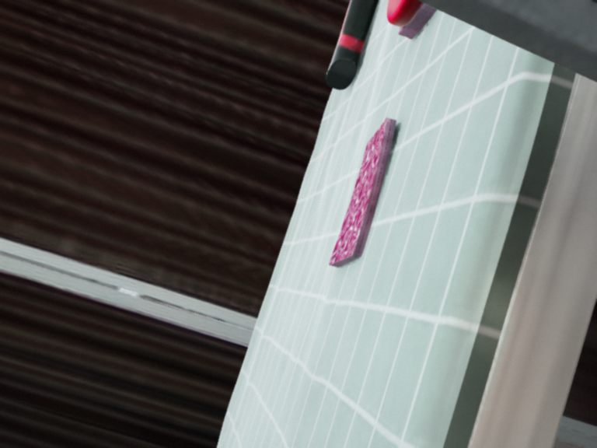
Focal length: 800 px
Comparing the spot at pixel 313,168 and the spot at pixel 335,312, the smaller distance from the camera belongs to the spot at pixel 335,312.
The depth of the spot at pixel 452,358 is twenty-eight centimetres.
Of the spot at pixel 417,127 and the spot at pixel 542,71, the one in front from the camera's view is the spot at pixel 542,71.
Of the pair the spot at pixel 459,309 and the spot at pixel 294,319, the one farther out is the spot at pixel 294,319.
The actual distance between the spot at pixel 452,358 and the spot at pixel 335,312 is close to twenty centimetres.
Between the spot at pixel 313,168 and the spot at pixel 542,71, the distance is fifty-six centimetres.
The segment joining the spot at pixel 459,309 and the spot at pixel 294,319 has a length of thirty-six centimetres.
